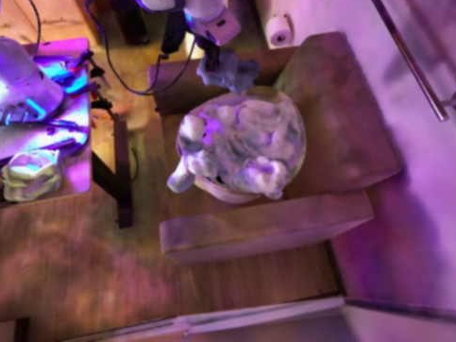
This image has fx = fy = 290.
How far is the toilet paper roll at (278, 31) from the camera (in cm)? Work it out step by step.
Physical size: about 15.5 cm
Opposite edges: (274, 17), (283, 45)
Size in pixels = sqrt((283 - 274)^2 + (45 - 17)^2) = 29 px
Depth = focal length * physical size / size in pixels = 290 * 15.5 / 29 = 155.0 cm
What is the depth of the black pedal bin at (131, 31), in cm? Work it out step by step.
Physical size: about 19.9 cm
Opposite edges: (117, 25), (143, 14)
Size in pixels = sqrt((143 - 117)^2 + (25 - 14)^2) = 28 px
Depth = focal length * physical size / size in pixels = 290 * 19.9 / 28 = 206.1 cm
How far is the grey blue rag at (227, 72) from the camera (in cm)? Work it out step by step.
Physical size: about 9.8 cm
Opposite edges: (223, 86), (234, 51)
Size in pixels = sqrt((234 - 223)^2 + (86 - 51)^2) = 37 px
Depth = focal length * physical size / size in pixels = 290 * 9.8 / 37 = 76.8 cm
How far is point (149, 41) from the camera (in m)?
2.16
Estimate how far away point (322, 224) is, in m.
0.92
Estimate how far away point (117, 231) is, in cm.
157.7
